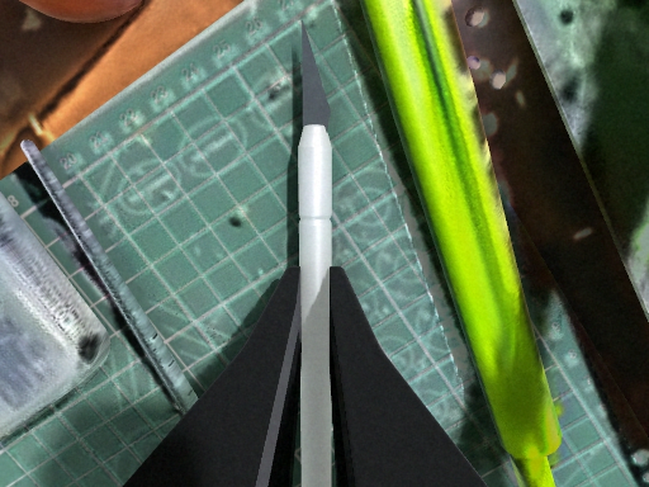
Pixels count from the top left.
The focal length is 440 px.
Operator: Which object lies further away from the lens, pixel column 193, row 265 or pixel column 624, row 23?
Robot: Pixel column 193, row 265
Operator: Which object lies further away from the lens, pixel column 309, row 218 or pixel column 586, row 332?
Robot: Pixel column 586, row 332
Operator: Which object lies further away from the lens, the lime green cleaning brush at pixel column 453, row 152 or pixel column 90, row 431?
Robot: Pixel column 90, row 431
